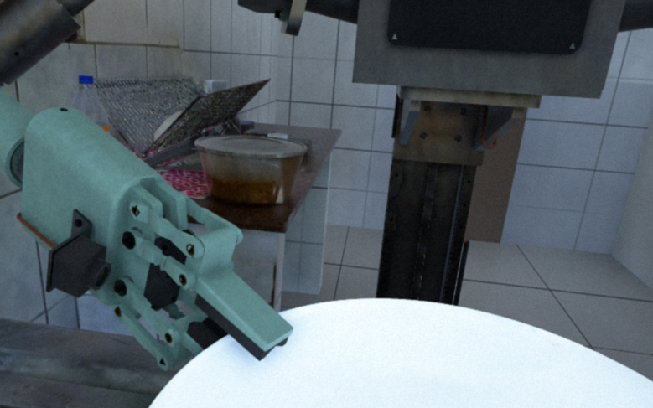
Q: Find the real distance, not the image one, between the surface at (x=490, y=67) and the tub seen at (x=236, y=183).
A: 70.6 centimeters
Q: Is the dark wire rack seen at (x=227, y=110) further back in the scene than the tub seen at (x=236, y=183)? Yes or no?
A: yes
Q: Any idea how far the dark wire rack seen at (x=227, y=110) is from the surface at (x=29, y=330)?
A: 122.5 centimeters
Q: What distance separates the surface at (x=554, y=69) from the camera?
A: 56.1 centimeters
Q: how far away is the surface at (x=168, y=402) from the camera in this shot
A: 21.4 centimeters
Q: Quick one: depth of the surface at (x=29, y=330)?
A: 48.1 centimeters
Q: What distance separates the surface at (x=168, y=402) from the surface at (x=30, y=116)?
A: 24.8 centimeters
